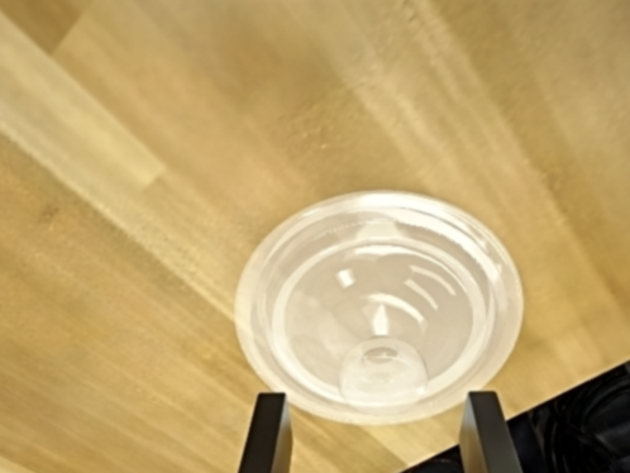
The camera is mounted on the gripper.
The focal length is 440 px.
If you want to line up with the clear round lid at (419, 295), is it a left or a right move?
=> right
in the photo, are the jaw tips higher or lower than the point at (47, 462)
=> Higher
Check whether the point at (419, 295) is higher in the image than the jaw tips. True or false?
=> True
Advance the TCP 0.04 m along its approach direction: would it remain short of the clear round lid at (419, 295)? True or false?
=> False
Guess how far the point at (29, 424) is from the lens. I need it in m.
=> 0.184
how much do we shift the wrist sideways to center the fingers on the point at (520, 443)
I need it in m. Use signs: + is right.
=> +0.156
